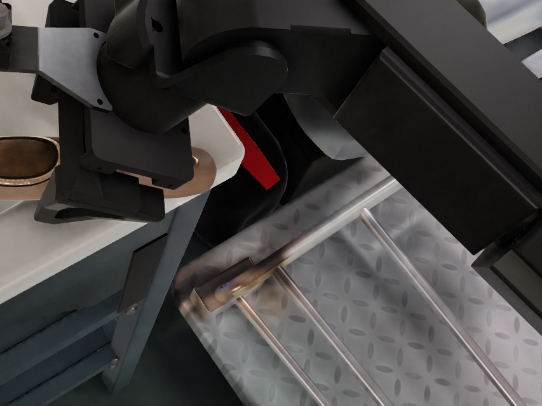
Question: Could you check if the point at <112, 281> is closer to the camera than 310 mm? Answer yes or no.
Answer: no

Question: Report the point-to-point distance between the point at <38, 401> and the point at <178, 262>. Reply in plain English.
Answer: approx 376 mm

Question: Calculate the distance from the point at <445, 77> to the point at <112, 281>. Reply in plain English.
Answer: About 431 mm apart.

Question: Is the point at <458, 262> in excess of 3000 mm from the lens? Answer yes or no.
Answer: no

Question: What distance is the point at <109, 92> from the camera at? Reply in plain English.
Answer: Roughly 458 mm from the viewpoint.

Question: For my depth test, please say which of the point at <178, 262> and the point at <445, 77> is the farther object. Reply in plain English.
Answer: It's the point at <178, 262>.

Question: For my depth test, please say which of the point at <38, 401> and the point at <403, 179> is the farther object. Reply in plain English.
Answer: That's the point at <38, 401>.

